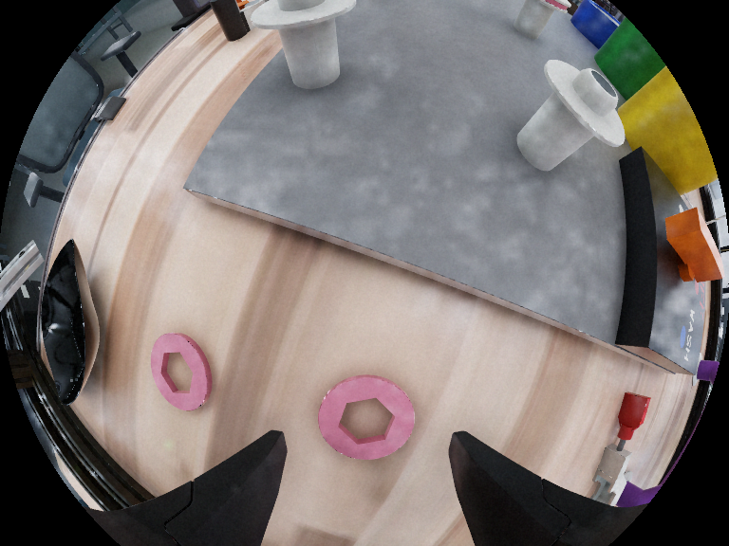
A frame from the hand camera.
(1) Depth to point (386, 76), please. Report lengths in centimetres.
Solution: 9.3 cm
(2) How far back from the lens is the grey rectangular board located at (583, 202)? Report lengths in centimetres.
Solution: 8.6 cm
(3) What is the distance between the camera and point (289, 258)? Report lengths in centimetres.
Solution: 9.7 cm
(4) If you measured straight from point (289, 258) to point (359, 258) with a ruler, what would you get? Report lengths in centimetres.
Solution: 2.7 cm
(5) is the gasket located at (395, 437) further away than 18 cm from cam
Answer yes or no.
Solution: no
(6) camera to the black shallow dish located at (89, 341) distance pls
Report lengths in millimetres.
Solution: 72 mm
